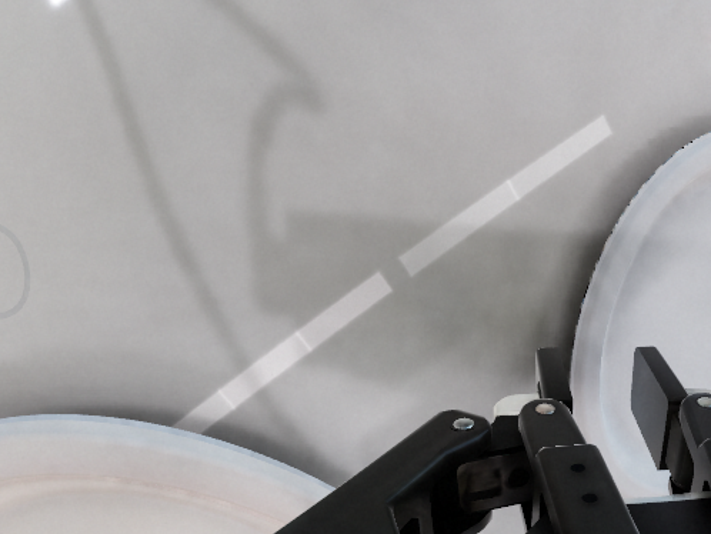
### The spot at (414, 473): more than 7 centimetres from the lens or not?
yes

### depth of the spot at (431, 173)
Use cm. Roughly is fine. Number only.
15

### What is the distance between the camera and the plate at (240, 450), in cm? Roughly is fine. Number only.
14

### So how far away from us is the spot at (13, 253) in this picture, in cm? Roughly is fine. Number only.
14

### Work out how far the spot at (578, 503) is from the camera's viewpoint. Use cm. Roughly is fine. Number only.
8

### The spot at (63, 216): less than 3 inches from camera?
no

